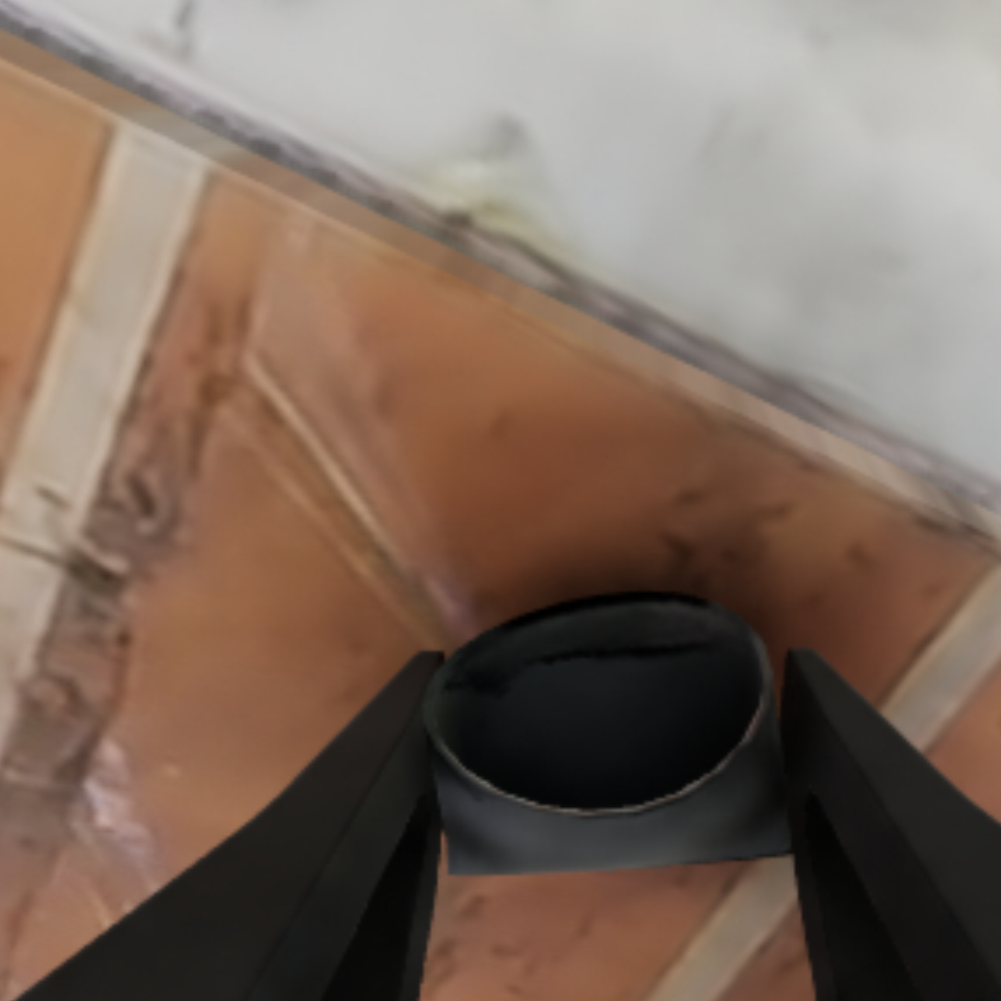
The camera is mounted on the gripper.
The span of the dark sleeve @ (533, 768) from edge to edge is 1.3 inches.
The distance from the camera to the dark sleeve @ (533, 768) is 4.2 inches.
